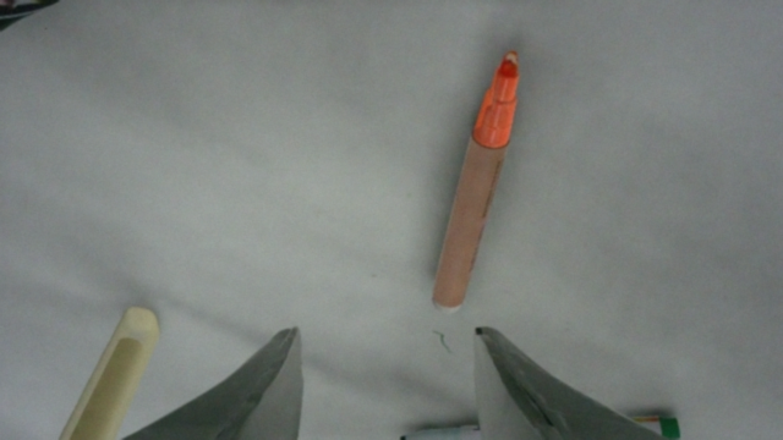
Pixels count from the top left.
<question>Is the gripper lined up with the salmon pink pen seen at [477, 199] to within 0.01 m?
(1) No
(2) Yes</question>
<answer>1</answer>
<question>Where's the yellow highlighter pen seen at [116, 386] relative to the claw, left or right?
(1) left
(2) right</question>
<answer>1</answer>
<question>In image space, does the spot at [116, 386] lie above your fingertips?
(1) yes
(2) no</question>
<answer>2</answer>
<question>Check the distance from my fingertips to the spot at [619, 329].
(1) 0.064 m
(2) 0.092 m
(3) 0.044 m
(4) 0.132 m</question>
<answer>4</answer>
